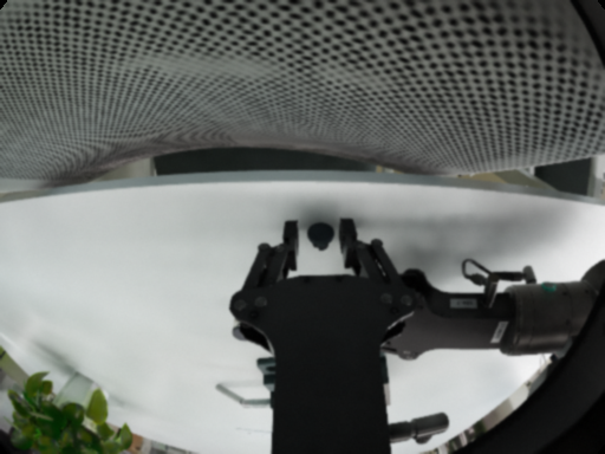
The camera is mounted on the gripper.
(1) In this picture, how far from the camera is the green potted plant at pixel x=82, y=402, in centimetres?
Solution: 35.0 cm
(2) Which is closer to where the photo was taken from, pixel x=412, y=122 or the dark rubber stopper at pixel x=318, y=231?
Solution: pixel x=412, y=122
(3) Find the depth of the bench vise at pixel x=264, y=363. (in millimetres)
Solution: 268 mm
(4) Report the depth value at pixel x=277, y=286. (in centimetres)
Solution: 12.3 cm
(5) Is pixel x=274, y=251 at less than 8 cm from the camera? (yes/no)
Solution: no
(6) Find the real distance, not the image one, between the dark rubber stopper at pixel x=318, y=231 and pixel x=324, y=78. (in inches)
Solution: 4.4 in
